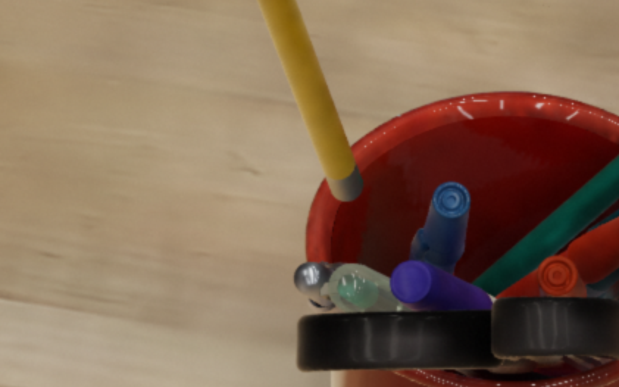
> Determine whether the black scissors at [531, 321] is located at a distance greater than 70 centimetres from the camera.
yep
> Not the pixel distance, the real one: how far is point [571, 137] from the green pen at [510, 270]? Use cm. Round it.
Taking depth into account, point [571, 137] and the green pen at [510, 270] are 4 centimetres apart.
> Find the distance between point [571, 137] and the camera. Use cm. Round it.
In camera coordinates, point [571, 137] has a depth of 112 centimetres.
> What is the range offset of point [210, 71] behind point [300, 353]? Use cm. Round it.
Seen from the camera, point [210, 71] lies further off than point [300, 353] by about 24 centimetres.
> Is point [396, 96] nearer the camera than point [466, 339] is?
nope
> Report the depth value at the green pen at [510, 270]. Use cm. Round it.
The scene depth at the green pen at [510, 270] is 114 centimetres.
